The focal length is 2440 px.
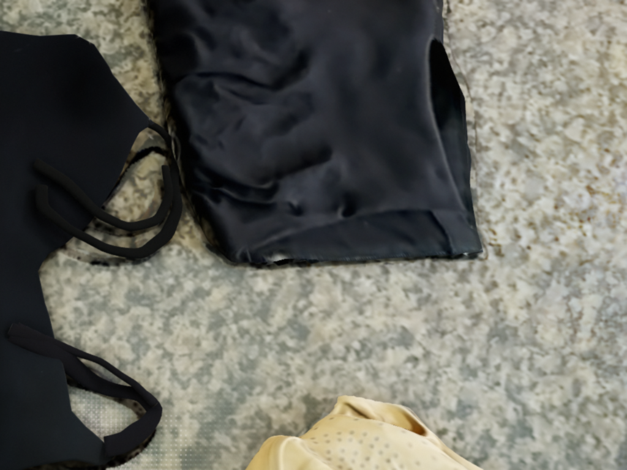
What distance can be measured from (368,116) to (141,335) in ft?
0.739

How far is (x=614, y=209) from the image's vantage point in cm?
169.9

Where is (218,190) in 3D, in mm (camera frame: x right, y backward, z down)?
(-63, -1621, -29)

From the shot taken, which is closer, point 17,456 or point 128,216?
point 17,456

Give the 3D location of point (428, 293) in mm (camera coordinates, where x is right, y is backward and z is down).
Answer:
(77, -1637, 39)

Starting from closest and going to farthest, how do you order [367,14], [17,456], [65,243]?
[17,456]
[65,243]
[367,14]

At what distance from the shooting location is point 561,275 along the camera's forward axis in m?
1.665

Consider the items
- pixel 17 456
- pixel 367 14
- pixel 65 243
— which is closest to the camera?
pixel 17 456

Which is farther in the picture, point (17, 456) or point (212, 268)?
point (212, 268)

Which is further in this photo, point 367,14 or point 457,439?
point 367,14

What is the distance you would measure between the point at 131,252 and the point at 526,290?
270mm

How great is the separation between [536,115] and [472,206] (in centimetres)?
9.7

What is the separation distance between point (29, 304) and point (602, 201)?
0.413 metres

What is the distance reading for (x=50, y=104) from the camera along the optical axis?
5.340 feet

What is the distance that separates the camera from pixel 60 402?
1.530 metres

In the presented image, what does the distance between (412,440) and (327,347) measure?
0.332 ft

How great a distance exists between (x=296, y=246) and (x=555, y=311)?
0.183 meters

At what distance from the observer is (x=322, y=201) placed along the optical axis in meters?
1.635

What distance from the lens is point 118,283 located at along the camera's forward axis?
1592 millimetres

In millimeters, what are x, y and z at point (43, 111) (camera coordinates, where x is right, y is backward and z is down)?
(-179, -1624, -82)

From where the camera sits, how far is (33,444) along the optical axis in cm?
150.4

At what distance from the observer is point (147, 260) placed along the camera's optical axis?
1604mm

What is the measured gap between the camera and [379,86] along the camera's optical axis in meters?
1.675
